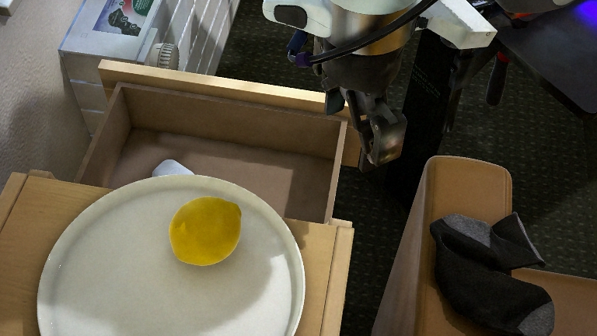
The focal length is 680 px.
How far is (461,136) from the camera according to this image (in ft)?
5.73

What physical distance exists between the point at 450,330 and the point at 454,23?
325mm

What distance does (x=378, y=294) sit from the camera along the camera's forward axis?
148.3 cm

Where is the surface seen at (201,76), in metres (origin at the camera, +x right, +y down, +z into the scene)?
(-0.136, -0.128, 0.953)

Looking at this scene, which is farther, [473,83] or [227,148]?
[473,83]

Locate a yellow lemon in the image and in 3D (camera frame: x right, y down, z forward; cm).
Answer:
(213,239), at (-8.3, 7.0, 66.4)

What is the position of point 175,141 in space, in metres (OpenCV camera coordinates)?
(-0.186, -0.039, 1.025)

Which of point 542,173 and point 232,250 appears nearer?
point 232,250

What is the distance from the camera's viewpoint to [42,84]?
3.372 ft

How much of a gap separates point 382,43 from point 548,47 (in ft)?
1.46

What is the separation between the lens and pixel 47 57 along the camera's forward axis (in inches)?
40.63

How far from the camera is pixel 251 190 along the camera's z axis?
980mm

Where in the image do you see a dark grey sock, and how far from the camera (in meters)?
(531, 311), 0.712 meters

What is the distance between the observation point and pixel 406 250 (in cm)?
93.7

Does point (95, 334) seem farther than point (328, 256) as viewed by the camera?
No

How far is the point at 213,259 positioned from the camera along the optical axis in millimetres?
676

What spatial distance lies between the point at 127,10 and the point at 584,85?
0.71 metres

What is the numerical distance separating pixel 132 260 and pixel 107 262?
2.6 centimetres

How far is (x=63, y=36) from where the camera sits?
1073mm
